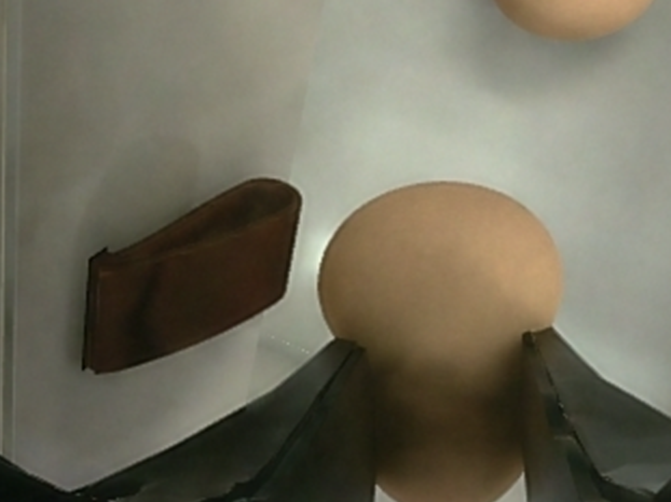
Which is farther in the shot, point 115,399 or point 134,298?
point 115,399

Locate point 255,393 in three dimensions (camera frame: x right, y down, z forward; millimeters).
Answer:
(-23, 44, 286)

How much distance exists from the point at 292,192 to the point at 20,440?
0.05 m

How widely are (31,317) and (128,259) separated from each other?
0.050 ft

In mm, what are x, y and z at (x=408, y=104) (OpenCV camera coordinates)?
(21, -41, 238)

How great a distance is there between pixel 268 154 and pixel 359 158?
90mm

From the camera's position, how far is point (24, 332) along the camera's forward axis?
0.12 meters

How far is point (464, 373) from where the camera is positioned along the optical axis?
126mm

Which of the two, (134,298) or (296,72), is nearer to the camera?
(134,298)

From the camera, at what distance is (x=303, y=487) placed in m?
0.09

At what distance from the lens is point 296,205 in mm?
146

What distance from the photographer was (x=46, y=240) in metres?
0.12

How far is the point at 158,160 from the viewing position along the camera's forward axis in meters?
0.13

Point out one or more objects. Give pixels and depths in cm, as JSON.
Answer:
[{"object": "beige makeup sponge", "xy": [443, 363], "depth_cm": 12.5}]

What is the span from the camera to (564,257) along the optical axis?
0.24 metres

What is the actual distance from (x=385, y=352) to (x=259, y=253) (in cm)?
2.9

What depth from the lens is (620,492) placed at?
0.06m
